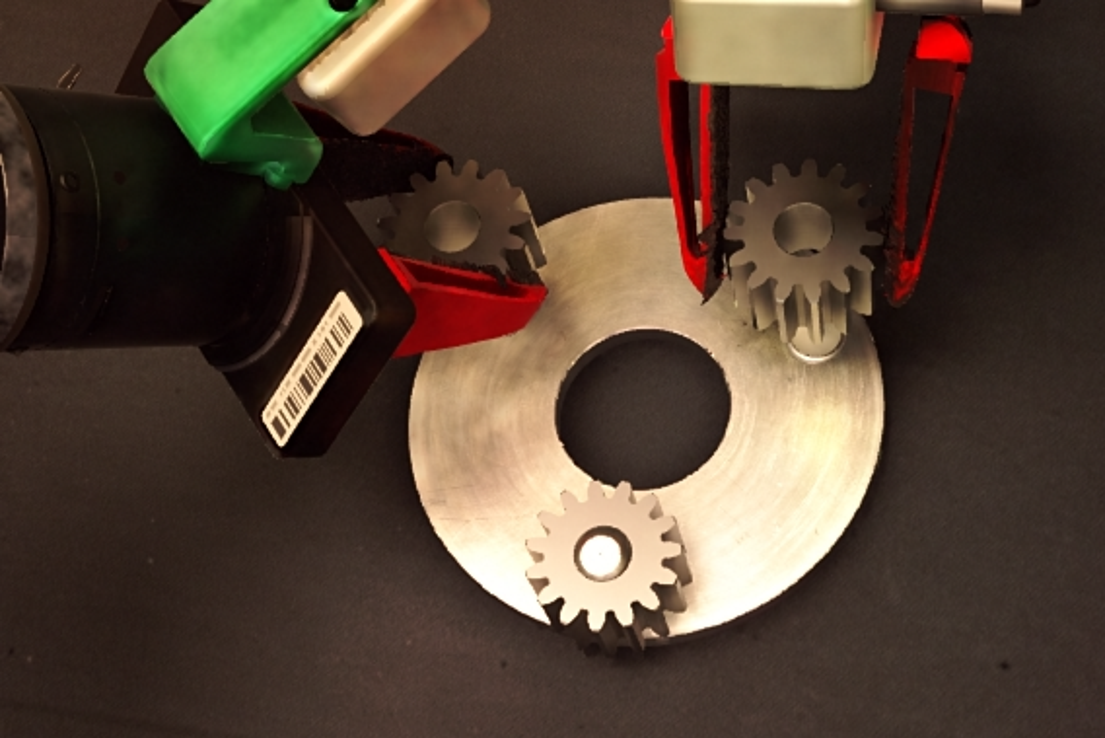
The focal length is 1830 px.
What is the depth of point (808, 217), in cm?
48.0
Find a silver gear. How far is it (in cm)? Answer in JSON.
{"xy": [798, 219], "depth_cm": 48.1}
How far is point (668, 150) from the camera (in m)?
0.464
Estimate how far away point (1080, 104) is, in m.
0.552
